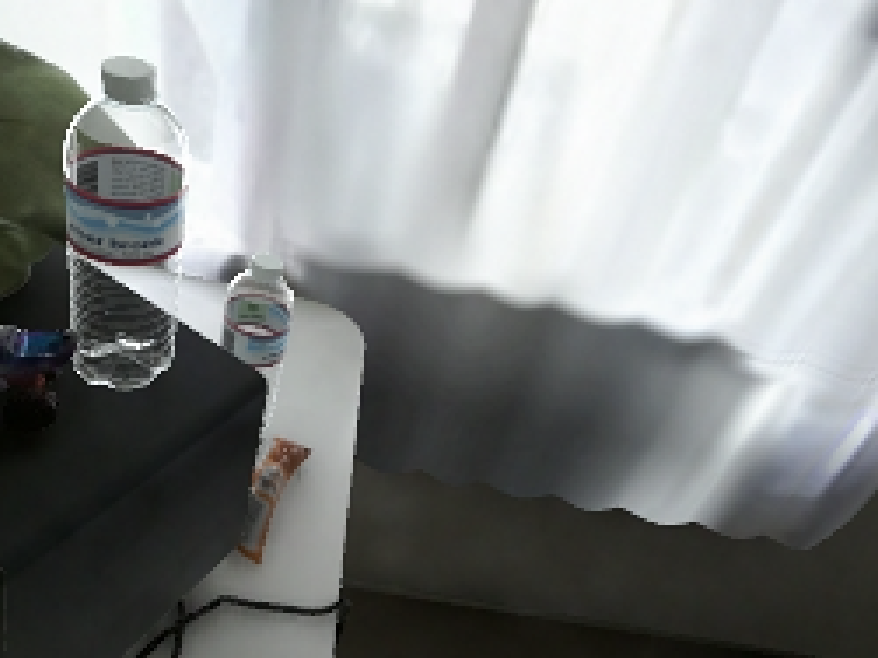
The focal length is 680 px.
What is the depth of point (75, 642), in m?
0.405
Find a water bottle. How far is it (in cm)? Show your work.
Location: (148, 141)
Edge pixels: (66, 239), (184, 239)
Size in pixels = 184 - 66 = 118 px
Physical size ~ 6.1 cm
Depth = focal length * physical size / size in pixels = 680 * 6.1 / 118 = 35.2 cm
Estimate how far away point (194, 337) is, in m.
0.483
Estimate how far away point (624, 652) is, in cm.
142.0
